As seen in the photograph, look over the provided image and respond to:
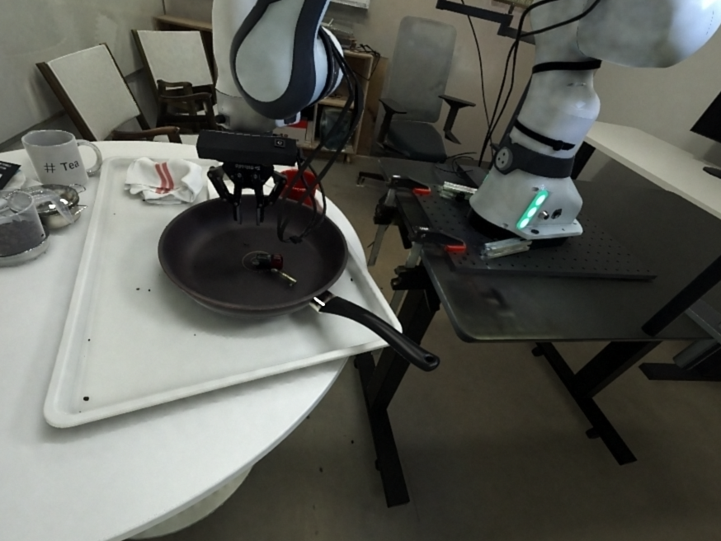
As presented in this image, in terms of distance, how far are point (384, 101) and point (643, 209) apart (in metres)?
1.374

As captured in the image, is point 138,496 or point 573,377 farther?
point 573,377

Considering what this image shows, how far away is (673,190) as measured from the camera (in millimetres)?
1521

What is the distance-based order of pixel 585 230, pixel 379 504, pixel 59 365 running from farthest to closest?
pixel 379 504 > pixel 585 230 > pixel 59 365

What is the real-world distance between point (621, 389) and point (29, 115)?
2.604 m

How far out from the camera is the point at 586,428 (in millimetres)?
1377

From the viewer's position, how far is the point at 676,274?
2.411 ft

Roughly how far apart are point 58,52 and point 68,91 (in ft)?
0.729

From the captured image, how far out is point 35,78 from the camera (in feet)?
3.759

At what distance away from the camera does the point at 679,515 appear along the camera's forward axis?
3.938 feet

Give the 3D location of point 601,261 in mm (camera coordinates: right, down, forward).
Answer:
(470, -21, 683)

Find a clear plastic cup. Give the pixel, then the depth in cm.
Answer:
(4, 223), 46.7 cm

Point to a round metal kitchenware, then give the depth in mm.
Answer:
(11, 259), 498 mm

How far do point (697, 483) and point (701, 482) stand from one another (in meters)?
0.024

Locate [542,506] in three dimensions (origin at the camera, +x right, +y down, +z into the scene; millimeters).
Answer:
(570, 744, 1127)

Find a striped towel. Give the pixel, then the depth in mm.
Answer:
(181, 184), 693 mm

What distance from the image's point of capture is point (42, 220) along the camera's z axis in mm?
558

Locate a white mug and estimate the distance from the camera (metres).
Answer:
[45,148], 0.603 metres

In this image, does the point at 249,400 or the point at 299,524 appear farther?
the point at 299,524

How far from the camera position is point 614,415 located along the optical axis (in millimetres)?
1451

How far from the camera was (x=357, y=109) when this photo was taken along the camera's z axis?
44.1 centimetres
